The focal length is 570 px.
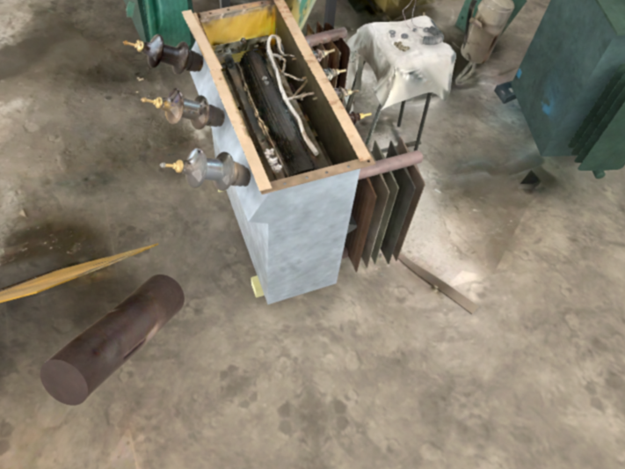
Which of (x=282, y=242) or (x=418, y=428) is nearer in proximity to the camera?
(x=282, y=242)

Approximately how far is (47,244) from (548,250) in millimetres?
2509

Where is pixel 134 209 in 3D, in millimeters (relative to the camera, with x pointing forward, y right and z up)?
(2887, -913, 127)

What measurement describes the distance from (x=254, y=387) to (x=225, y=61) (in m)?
1.399

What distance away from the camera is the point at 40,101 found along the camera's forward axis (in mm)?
3246

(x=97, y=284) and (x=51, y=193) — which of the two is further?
(x=51, y=193)

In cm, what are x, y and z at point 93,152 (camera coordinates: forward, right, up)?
(306.7, -120.3, 44.9)

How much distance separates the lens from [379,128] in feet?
11.003

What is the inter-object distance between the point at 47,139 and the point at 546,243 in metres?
2.738

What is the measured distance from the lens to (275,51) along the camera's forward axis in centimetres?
244.9

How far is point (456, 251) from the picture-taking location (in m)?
2.913

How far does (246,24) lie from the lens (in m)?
2.376

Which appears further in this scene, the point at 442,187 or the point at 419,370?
the point at 442,187

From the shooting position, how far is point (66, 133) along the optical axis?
3128 mm

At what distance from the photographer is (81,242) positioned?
2753mm

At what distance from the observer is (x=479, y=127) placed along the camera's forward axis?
11.228 ft

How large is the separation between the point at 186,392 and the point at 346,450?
70.3cm
